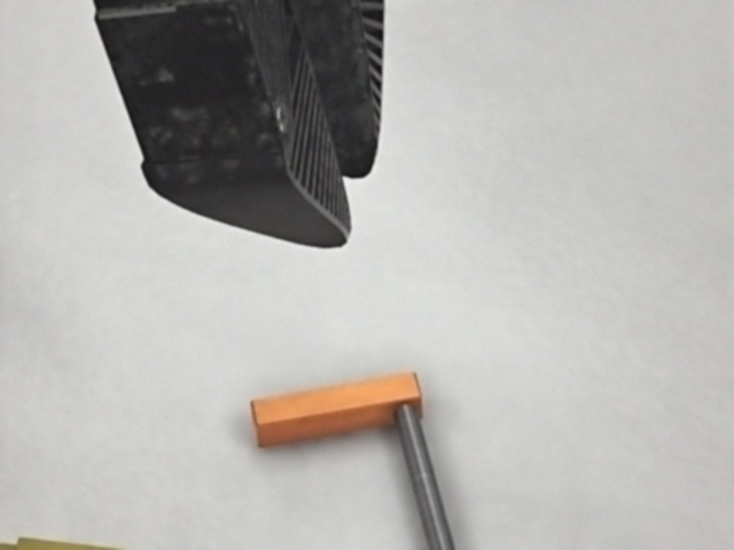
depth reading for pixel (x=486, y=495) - 0.552m.
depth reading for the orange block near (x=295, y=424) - 0.559m.
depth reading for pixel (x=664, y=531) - 0.542m.
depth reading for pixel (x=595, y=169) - 0.627m.
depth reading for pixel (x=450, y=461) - 0.559m.
